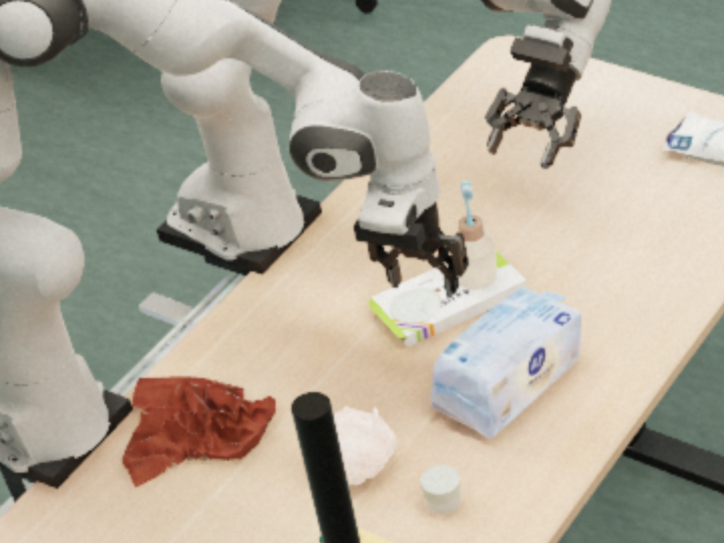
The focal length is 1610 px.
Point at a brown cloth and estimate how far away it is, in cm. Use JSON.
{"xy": [222, 429], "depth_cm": 227.6}
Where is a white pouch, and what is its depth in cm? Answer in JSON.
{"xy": [690, 141], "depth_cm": 270.0}
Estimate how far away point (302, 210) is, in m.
2.619
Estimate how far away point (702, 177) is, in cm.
268.5
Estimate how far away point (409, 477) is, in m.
2.241
